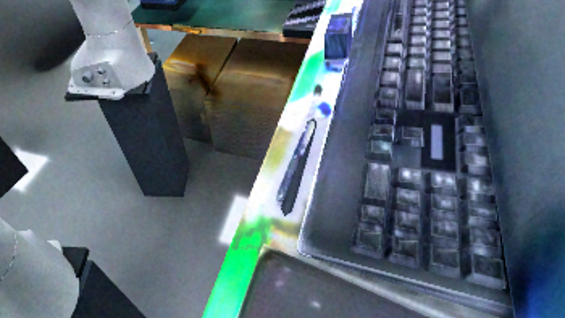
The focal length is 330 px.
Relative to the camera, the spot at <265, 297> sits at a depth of 217 millimeters.
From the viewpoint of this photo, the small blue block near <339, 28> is 368 millimeters away.
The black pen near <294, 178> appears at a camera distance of 275 millimeters.
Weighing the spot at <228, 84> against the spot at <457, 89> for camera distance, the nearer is the spot at <457, 89>.
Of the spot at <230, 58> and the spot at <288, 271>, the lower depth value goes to the spot at <288, 271>.
